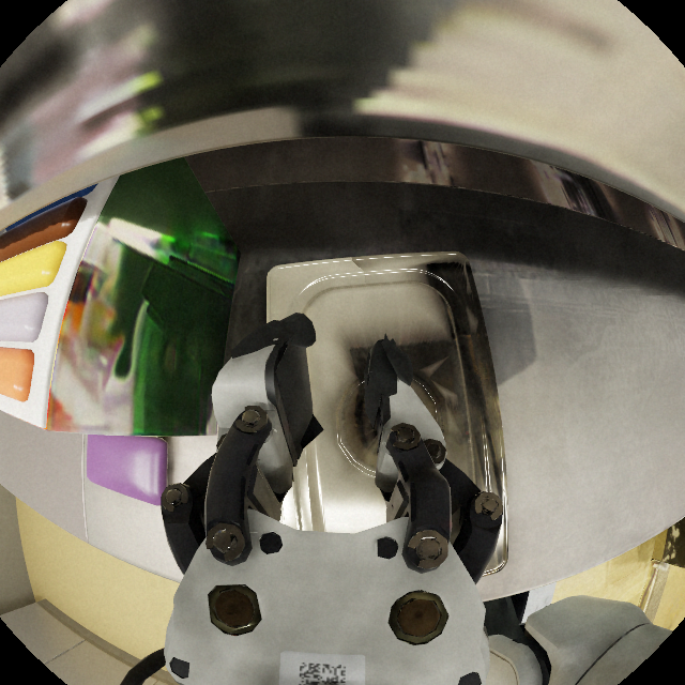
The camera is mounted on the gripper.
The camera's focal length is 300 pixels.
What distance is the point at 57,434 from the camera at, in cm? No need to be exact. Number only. 22
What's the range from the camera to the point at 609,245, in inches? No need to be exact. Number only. 10
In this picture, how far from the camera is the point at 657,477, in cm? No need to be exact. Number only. 18
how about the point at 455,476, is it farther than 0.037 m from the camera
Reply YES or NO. YES
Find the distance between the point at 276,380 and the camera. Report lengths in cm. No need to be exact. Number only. 9
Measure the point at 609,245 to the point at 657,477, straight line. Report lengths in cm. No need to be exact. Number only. 28
